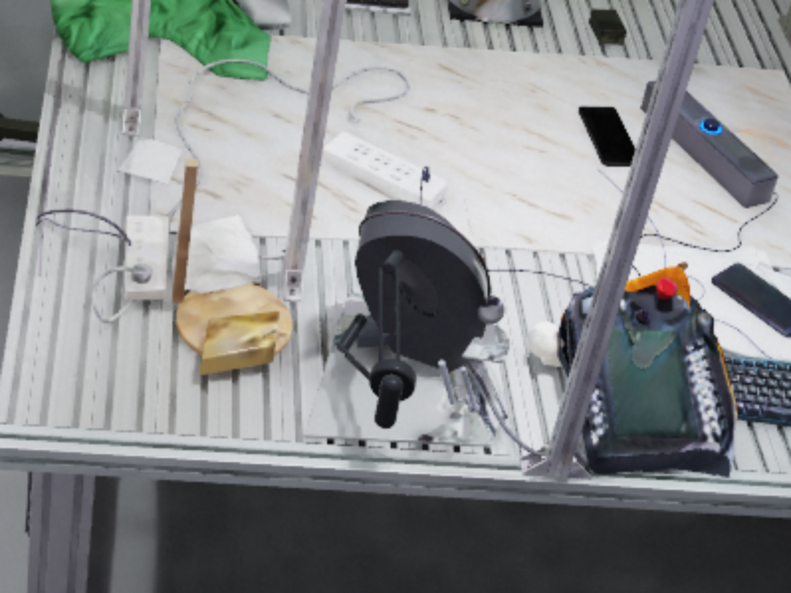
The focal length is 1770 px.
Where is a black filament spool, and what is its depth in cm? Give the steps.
Pixel: (391, 350)
Endpoints: (399, 441), (455, 228)
Size in pixels = sqrt((455 - 399)^2 + (441 - 228)^2) = 220 px
Physical size ≈ 31.1 cm
Distance = focal length * physical size / size in pixels = 1770 * 31.1 / 220 = 250.2 cm
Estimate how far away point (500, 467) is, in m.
2.497
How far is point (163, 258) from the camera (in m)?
2.734
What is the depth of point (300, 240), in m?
2.714
